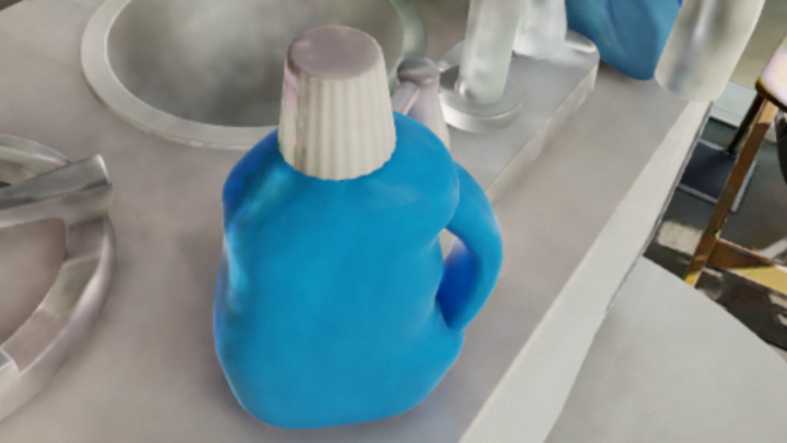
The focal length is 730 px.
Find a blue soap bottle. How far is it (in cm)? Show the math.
Location: (298, 318)
Edge pixels: (214, 290), (503, 248)
Size in the image = sqrt((503 - 214)**2 + (290 - 248)**2) = 292 px
Physical size ~ 7.1 cm
Depth = focal length * physical size / size in the image = 730 * 7.1 / 292 = 17.8 cm
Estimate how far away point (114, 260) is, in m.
0.254
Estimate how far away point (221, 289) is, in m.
0.177
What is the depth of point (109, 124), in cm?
30.6
